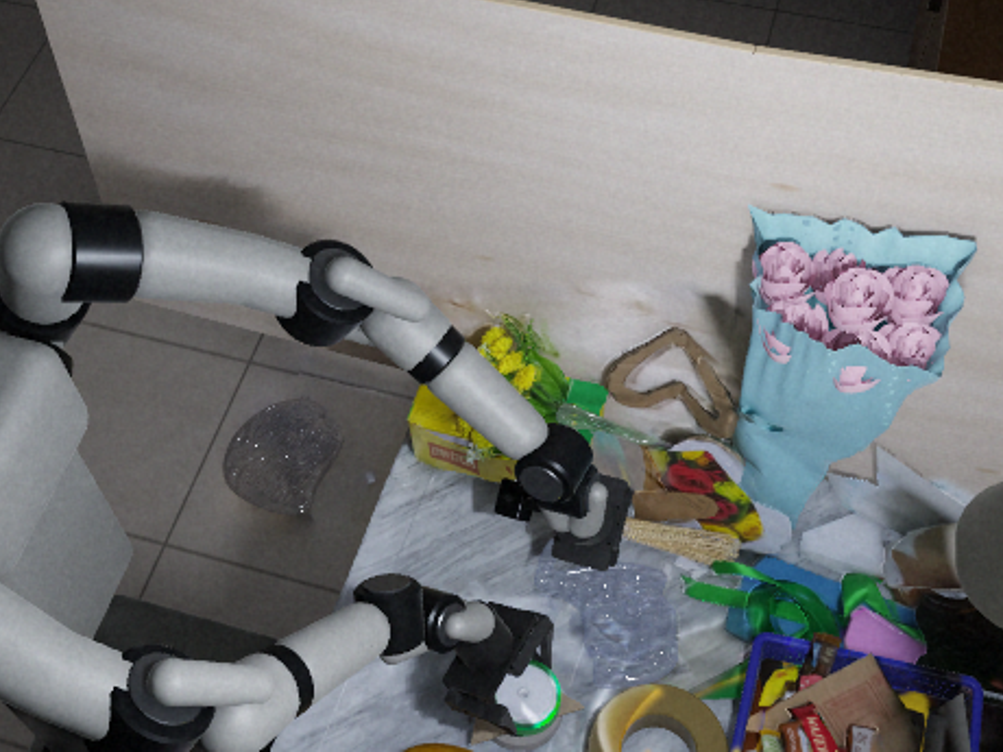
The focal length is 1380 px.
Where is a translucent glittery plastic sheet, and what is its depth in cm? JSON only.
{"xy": [618, 648], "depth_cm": 154.4}
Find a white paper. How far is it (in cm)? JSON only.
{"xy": [914, 498], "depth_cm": 153.6}
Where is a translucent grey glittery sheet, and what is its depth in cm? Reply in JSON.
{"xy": [297, 441], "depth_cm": 250.4}
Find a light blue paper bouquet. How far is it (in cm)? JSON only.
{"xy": [842, 356], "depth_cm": 124.2}
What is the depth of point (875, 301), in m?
1.302
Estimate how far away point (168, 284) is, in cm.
122.3
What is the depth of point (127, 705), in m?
1.034
